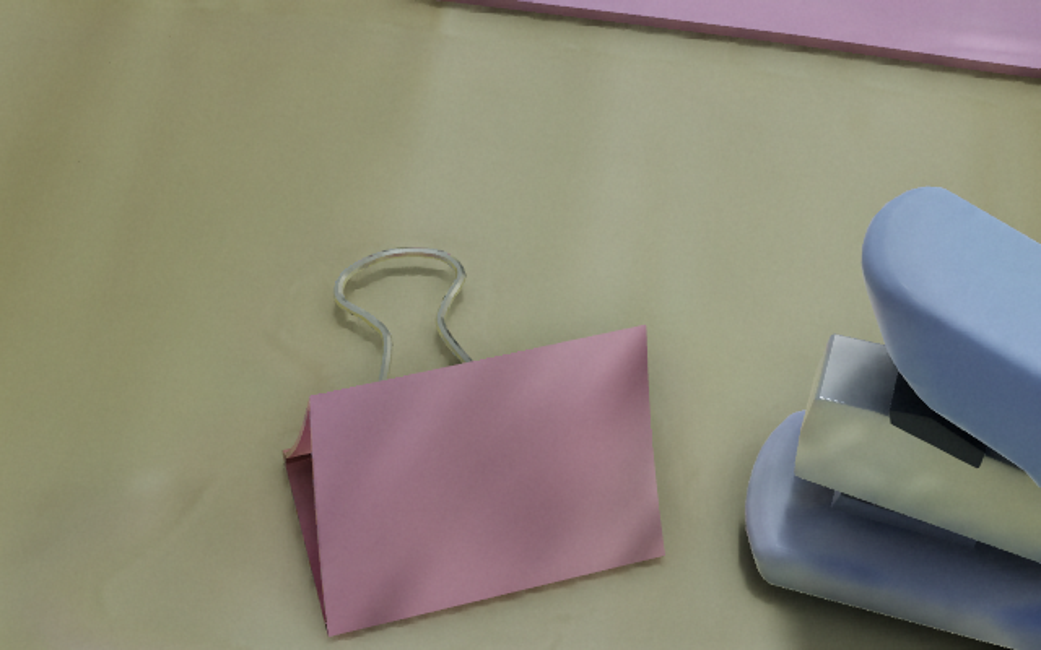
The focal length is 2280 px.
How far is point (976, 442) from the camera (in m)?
0.302
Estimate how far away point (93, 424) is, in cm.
33.5
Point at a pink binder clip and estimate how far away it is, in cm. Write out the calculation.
Position in the image: (509, 499)
Edge pixels: (283, 461), (647, 373)
Size in the image = √((647 − 283)² + (461 − 373)²) = 374 px
Actual size ≈ 5.4 cm
Depth = focal length × actual size / size in the image = 2280 × 5.4 / 374 = 32.9 cm
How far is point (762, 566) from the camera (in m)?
0.321
